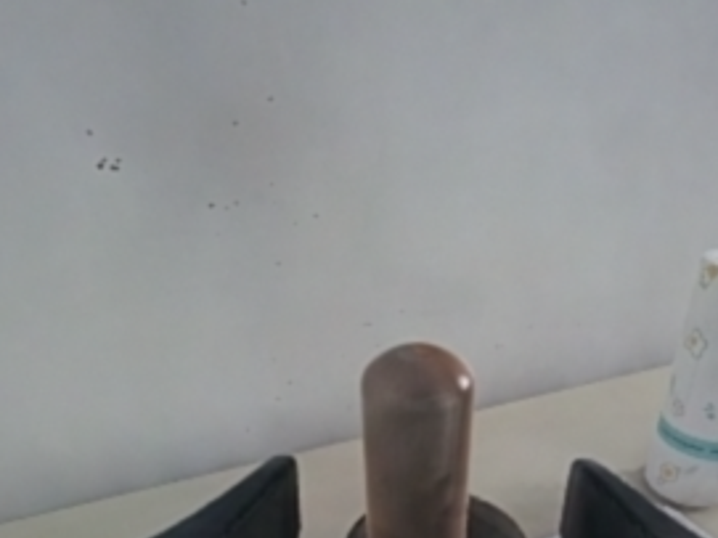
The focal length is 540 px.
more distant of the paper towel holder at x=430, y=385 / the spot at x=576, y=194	the spot at x=576, y=194
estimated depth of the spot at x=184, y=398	21.6 in
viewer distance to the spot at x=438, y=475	4.4 in
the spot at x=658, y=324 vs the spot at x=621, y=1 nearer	the spot at x=621, y=1
